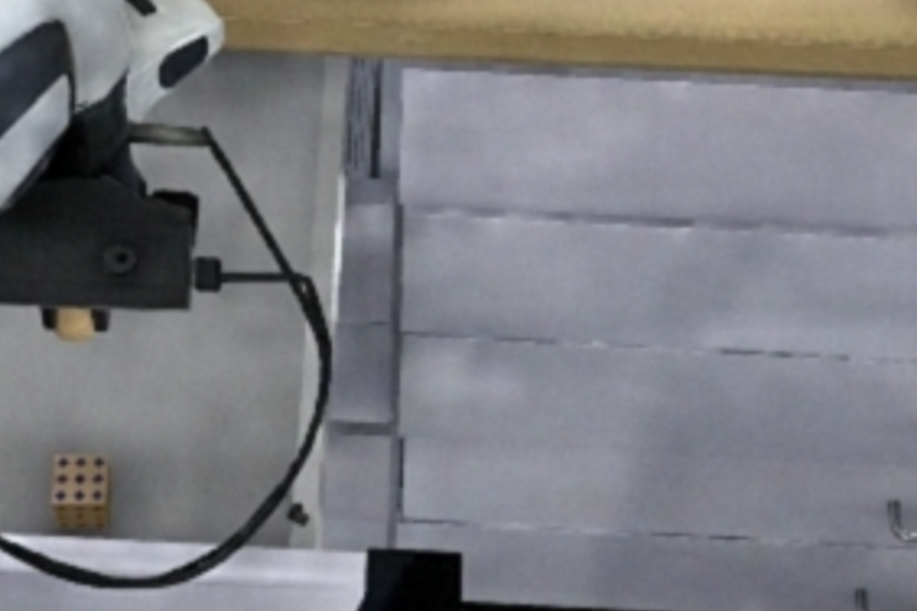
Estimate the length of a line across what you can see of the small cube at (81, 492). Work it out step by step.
Actual size ≈ 3.7 cm
Edge pixels: (81, 455), (81, 525)
Size in the image = 525 - 455 = 70 px
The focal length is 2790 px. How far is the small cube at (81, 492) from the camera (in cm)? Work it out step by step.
Distance from the camera = focal length · actual size / size in the image = 2790 · 3.7 / 70 = 147.5 cm
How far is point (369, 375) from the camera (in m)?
1.792
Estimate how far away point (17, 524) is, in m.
1.472
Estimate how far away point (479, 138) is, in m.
1.556
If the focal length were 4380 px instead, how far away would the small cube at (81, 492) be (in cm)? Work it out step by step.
Distance from the camera = focal length · actual size / size in the image = 4380 · 3.7 / 70 = 231.5 cm
